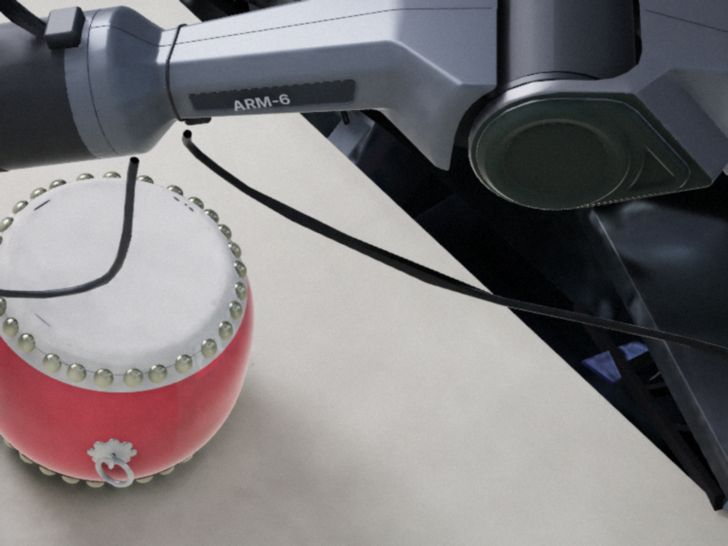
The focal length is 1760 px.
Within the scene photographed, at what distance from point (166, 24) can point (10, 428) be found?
1.077 ft

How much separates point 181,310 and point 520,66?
0.244 meters

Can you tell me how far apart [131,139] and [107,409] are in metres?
0.172

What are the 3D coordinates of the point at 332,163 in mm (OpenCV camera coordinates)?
(-18, -63, 1015)

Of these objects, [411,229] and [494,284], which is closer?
[411,229]

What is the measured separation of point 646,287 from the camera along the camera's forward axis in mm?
964

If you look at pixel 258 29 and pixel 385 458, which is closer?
pixel 258 29

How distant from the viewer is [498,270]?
1320 millimetres

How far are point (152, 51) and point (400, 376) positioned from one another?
32.3 cm

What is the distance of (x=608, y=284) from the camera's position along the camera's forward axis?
1024 mm

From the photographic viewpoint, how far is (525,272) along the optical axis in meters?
1.294

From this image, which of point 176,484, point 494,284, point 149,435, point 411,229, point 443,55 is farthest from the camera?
point 494,284

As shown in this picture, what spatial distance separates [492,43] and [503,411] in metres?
0.344

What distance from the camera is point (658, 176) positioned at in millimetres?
636

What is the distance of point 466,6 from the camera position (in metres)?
0.640

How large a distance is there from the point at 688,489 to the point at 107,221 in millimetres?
336

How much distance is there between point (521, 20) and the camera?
2.090 feet

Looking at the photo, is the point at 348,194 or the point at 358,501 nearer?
the point at 358,501

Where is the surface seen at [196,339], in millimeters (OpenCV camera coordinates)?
(-76, 30, 796)

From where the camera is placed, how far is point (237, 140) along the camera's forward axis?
1.013 metres

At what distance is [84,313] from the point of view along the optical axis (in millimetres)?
791

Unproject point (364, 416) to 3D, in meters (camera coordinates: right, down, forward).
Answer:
(0.000, 0.075, 0.915)

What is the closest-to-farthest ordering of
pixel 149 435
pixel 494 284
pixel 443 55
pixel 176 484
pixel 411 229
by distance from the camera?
pixel 443 55
pixel 149 435
pixel 176 484
pixel 411 229
pixel 494 284
